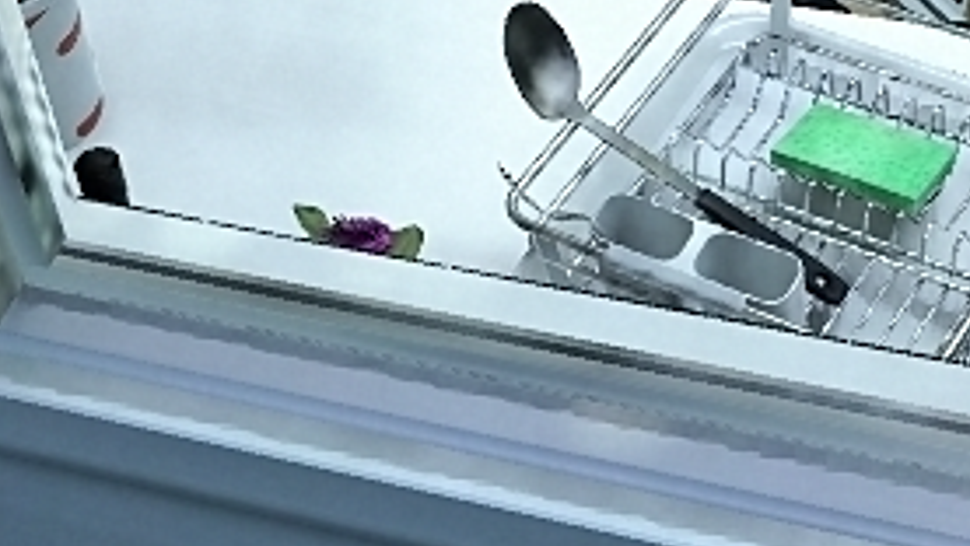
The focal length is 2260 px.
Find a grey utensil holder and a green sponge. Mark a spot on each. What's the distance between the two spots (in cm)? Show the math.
Grey utensil holder: at (719, 285), depth ≈ 152.7 cm
Green sponge: at (884, 176), depth ≈ 167.5 cm
Difference in the image plane ≈ 16.4 cm
Depth difference = 167.5 − 152.7 = 14.8 cm
Straight-line distance = √(difference in the image plane² + depth difference²) = √(16.4² + 14.8²) = 22.1 cm
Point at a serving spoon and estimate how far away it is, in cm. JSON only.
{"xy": [555, 57], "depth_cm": 166.7}
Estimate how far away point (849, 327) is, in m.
1.655
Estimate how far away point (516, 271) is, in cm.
171.2
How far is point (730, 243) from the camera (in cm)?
156.0
